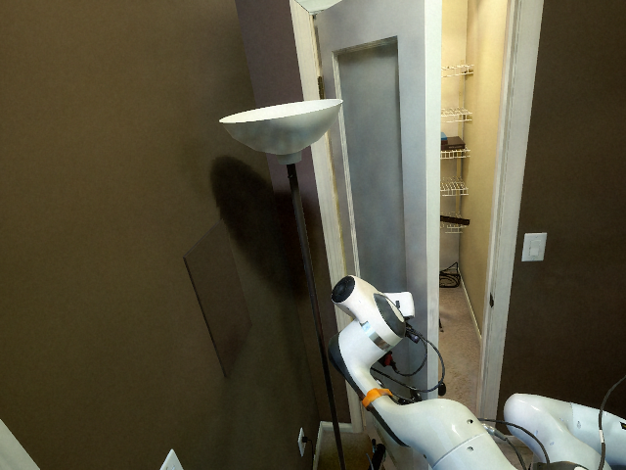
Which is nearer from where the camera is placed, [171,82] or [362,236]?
[171,82]

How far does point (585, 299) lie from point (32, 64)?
1791mm

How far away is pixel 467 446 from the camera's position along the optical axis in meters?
0.541

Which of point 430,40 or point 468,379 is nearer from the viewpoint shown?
point 430,40

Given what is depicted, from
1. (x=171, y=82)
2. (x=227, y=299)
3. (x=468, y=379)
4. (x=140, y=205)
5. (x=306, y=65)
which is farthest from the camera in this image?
(x=468, y=379)

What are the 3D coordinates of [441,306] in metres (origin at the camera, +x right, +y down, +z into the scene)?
(1.030, 0.576, 2.831)

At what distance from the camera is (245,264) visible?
3.703ft

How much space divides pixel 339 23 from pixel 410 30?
35.9cm

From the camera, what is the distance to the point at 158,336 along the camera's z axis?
2.331ft

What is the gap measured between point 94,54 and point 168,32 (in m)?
0.258

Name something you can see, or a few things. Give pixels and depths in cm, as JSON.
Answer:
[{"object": "floor lamp", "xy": [293, 134], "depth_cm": 72.0}]

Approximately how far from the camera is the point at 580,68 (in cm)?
106.5

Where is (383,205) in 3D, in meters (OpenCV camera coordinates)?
(0.207, -0.087, 1.032)

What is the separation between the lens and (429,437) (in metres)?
0.574

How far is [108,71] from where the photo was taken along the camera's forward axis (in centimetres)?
61.5

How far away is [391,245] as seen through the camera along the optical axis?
1052 mm

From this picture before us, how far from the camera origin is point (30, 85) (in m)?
0.481

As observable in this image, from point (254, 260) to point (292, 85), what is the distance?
625 millimetres
